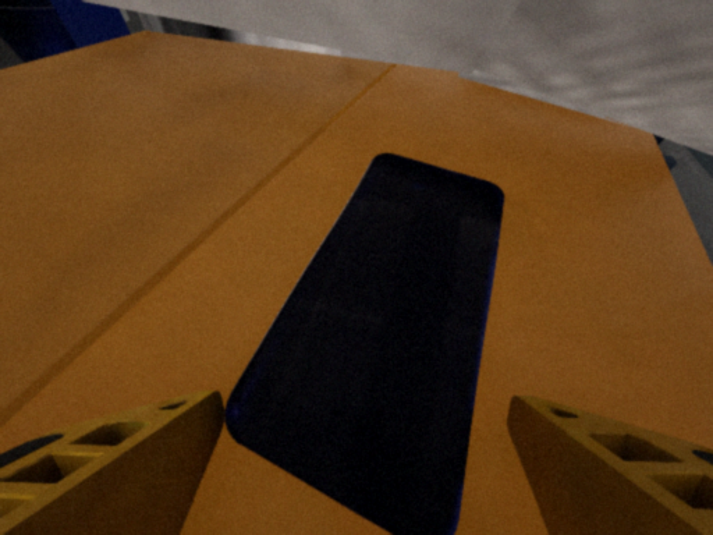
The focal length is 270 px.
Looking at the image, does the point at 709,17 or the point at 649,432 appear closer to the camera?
the point at 649,432

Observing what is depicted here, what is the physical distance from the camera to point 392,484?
80mm

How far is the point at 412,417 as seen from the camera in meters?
0.09

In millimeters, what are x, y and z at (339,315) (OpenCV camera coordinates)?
(-7, 20, 109)

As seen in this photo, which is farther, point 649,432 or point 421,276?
point 421,276

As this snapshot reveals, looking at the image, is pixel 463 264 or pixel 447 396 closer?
pixel 447 396

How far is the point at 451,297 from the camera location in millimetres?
116

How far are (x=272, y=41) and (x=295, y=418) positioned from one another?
1.117 feet

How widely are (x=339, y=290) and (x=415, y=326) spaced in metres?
0.04

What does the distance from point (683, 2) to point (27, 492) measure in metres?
0.27

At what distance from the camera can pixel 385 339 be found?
10.4 cm

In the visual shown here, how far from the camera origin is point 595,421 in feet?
0.22

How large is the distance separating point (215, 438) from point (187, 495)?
15 millimetres

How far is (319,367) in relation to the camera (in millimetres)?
97

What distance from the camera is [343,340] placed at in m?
0.10

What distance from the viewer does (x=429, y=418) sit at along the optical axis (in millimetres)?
90

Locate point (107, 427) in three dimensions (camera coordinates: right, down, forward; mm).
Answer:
(-62, 40, 67)
